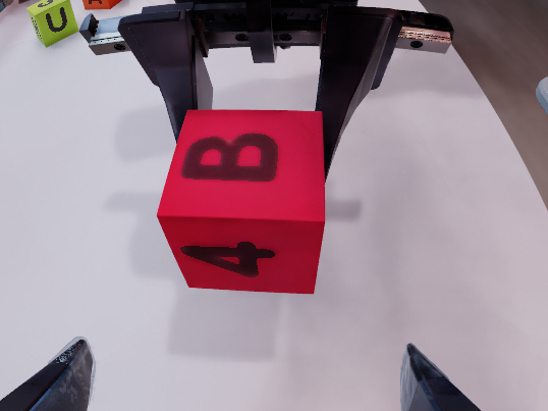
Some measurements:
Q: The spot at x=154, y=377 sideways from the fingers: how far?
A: 6.0 centimeters to the left.
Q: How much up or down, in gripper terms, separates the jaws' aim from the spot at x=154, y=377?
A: 9.5 centimeters down.
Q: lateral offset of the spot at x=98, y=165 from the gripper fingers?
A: 13.7 centimeters to the left.
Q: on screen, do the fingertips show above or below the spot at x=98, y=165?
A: Below.
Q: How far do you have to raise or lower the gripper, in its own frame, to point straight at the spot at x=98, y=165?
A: 2.0 centimeters down.
